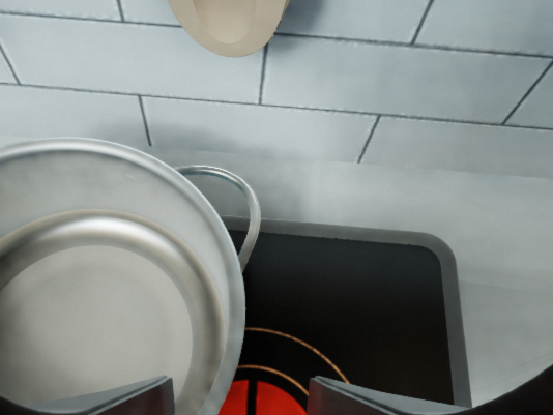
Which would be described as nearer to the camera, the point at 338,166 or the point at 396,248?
the point at 396,248

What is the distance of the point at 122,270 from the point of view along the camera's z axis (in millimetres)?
204

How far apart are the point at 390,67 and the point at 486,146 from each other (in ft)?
0.223

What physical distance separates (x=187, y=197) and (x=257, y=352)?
7.0 centimetres

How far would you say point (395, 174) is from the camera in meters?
0.243

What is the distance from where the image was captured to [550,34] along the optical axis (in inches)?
6.83

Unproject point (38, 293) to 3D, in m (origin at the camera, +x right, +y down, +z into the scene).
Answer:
(-0.096, 0.035, 0.196)

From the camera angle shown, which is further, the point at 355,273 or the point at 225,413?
the point at 355,273

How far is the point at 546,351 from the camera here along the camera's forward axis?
8.24 inches

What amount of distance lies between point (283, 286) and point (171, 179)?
2.73 inches

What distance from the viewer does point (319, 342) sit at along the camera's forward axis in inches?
7.83

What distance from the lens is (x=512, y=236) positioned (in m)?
0.233

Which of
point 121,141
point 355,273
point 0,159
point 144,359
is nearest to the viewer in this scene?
point 0,159

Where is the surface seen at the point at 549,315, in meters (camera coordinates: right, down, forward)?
(0.112, 0.045, 0.217)

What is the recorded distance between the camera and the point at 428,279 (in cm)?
21.6

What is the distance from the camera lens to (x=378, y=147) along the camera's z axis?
0.232 metres

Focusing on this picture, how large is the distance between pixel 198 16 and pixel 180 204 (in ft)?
0.205

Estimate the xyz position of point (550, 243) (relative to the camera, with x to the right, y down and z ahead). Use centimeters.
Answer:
(12.0, 1.6, 23.3)

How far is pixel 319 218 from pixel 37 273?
0.401ft

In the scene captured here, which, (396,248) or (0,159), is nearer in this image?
(0,159)

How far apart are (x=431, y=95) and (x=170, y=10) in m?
0.102

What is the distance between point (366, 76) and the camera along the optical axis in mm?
192

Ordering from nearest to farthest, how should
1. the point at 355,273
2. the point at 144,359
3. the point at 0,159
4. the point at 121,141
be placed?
the point at 0,159 < the point at 144,359 < the point at 355,273 < the point at 121,141
